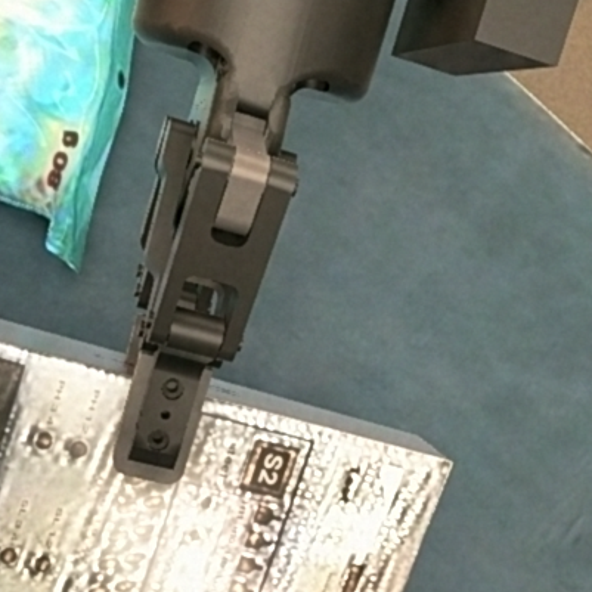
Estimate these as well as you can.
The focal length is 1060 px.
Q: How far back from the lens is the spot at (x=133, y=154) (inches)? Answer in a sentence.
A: The spot at (x=133, y=154) is at a depth of 18.2 inches.
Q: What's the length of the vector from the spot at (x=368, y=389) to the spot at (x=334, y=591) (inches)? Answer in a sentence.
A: Going straight from the spot at (x=368, y=389) to the spot at (x=334, y=591) covers 5.1 inches.
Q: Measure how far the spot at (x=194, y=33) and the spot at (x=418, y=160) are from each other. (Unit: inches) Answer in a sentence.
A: A straight line from the spot at (x=194, y=33) to the spot at (x=418, y=160) would be 8.9 inches long.
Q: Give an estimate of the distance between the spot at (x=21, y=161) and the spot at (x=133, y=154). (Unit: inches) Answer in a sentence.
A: The segment joining the spot at (x=21, y=161) and the spot at (x=133, y=154) has a length of 2.4 inches.
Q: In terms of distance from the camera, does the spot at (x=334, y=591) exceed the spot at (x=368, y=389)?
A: No.
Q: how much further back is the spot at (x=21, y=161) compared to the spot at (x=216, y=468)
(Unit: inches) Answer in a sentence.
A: The difference in camera distance, the spot at (x=21, y=161) minus the spot at (x=216, y=468), is 3.4 inches.
